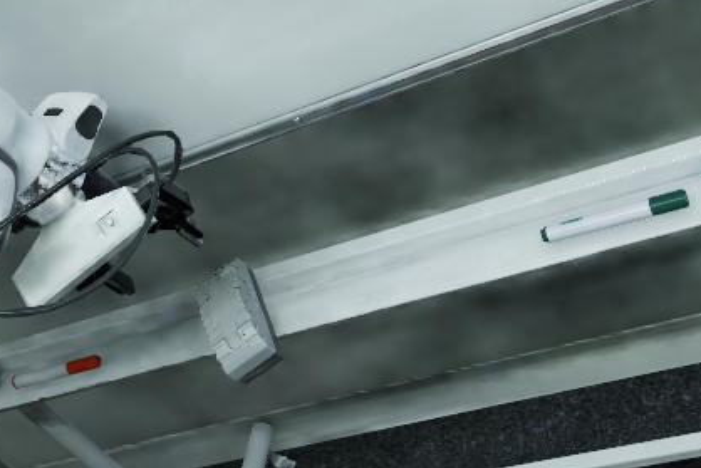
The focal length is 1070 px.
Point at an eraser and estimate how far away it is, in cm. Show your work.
Pixel: (238, 326)
Opposite edges: (206, 333), (268, 311)
Size in pixels = sqrt((268 - 206)**2 + (333 - 311)**2) = 66 px
Real size ~ 7.3 cm
Distance = focal length * real size / size in pixels = 1070 * 7.3 / 66 = 118.3 cm
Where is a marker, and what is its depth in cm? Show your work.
Pixel: (582, 228)
Opposite edges: (542, 235), (648, 208)
Size in pixels = sqrt((648 - 542)**2 + (235 - 208)**2) = 109 px
Real size ~ 10.7 cm
Distance = focal length * real size / size in pixels = 1070 * 10.7 / 109 = 105.0 cm
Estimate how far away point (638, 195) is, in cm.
104.3
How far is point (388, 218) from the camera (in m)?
1.54
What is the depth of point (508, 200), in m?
1.09
